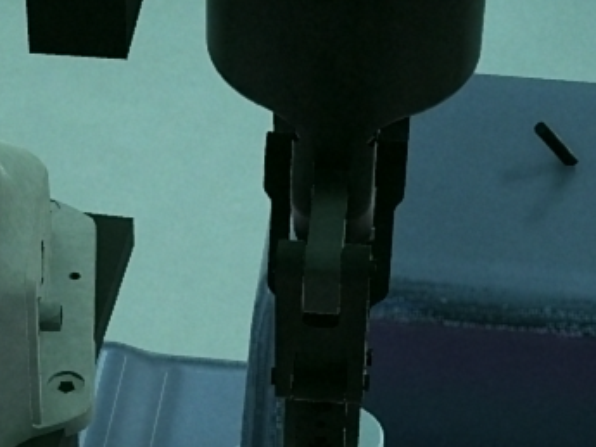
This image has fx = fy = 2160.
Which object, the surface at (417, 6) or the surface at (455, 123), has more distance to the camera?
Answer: The surface at (455, 123) is further away.
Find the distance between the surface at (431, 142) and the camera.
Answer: Its depth is about 1120 millimeters.
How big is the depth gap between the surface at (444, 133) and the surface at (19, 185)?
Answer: The surface at (444, 133) is farther by 158 millimeters.
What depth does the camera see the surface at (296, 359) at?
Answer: The surface at (296, 359) sits about 591 millimeters away.
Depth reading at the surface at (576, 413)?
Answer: I'd say 1063 millimeters.
